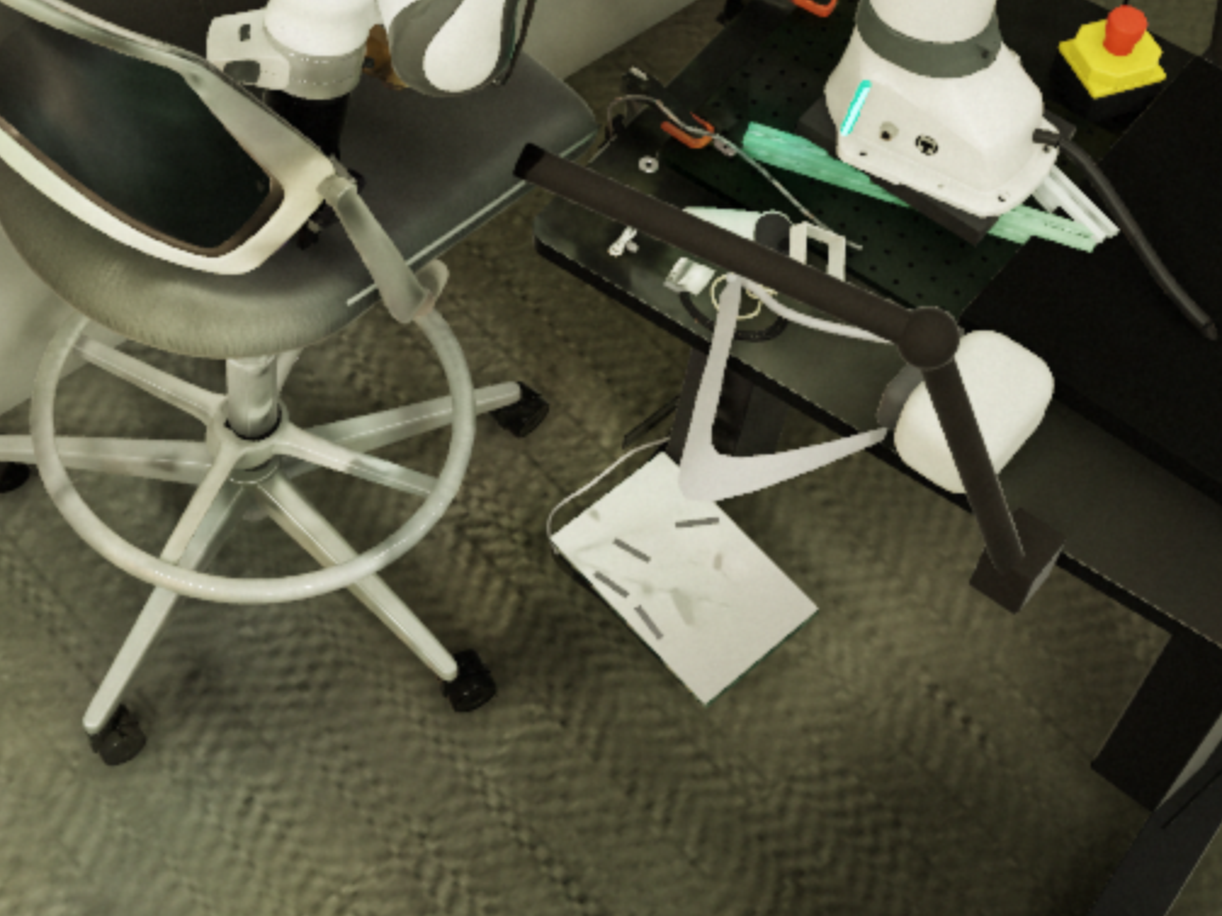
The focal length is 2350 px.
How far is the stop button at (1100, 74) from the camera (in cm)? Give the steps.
True size ~ 9.8 cm
Endpoints: (1064, 94), (1156, 44)
Size in pixels = sqrt((1156 - 1064)**2 + (94 - 44)**2) = 105 px
Depth = focal length * true size / size in pixels = 2350 * 9.8 / 105 = 219.3 cm
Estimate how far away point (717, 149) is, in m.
2.238
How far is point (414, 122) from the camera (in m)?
2.229
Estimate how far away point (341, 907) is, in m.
2.598
